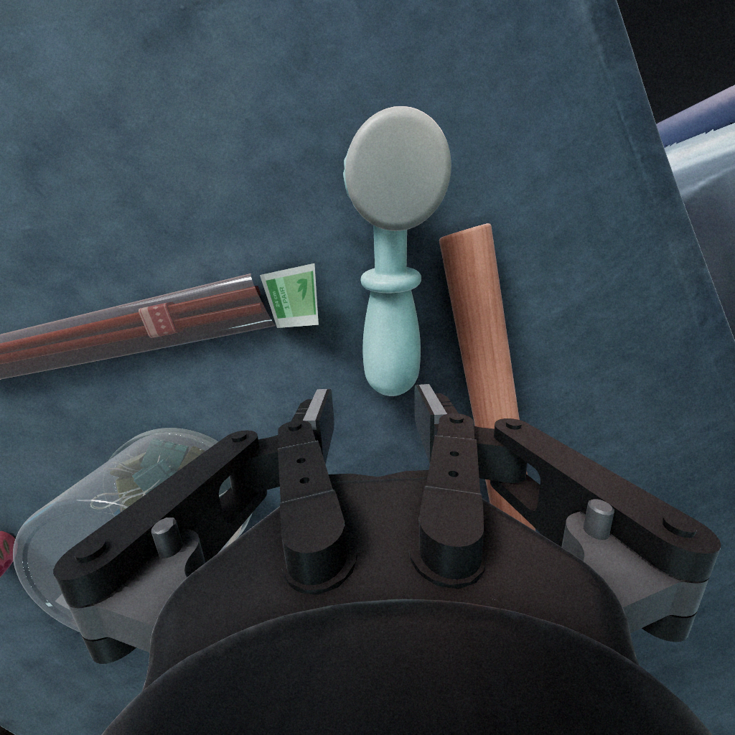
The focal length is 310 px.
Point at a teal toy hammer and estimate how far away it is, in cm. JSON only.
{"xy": [380, 184], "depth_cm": 9.9}
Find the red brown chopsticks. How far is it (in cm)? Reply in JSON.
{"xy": [78, 333], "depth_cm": 17.9}
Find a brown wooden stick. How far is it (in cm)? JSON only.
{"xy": [486, 367], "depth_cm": 16.7}
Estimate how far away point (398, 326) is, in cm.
15.0
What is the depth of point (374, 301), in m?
0.150
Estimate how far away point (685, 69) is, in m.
0.272
